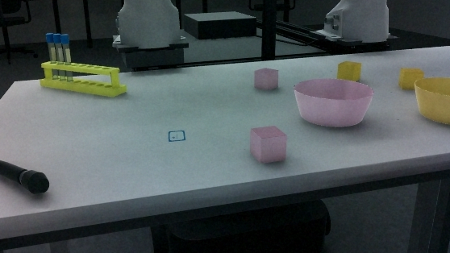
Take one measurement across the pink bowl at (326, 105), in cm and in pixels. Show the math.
Actual size ≈ 10.6 cm
Edge pixels: (296, 102), (370, 102)
Apparent size = 370 - 296 = 74 px
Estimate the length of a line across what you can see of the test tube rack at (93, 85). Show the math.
Actual size ≈ 5.7 cm
Edge pixels: (82, 92), (85, 64)
Apparent size = √((85 - 82)² + (92 - 64)²) = 28 px
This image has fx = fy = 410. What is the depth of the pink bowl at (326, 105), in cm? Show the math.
Distance = focal length × actual size / apparent size = 410 × 10.6 / 74 = 58.7 cm
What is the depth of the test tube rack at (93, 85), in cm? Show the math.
Distance = focal length × actual size / apparent size = 410 × 5.7 / 28 = 83.5 cm
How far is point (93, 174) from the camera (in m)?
0.501
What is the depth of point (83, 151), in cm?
56.5
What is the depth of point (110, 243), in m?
1.586
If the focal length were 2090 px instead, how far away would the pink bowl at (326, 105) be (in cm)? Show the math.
Distance = focal length × actual size / apparent size = 2090 × 10.6 / 74 = 299.4 cm
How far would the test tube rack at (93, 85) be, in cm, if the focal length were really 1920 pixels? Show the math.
Distance = focal length × actual size / apparent size = 1920 × 5.7 / 28 = 390.9 cm
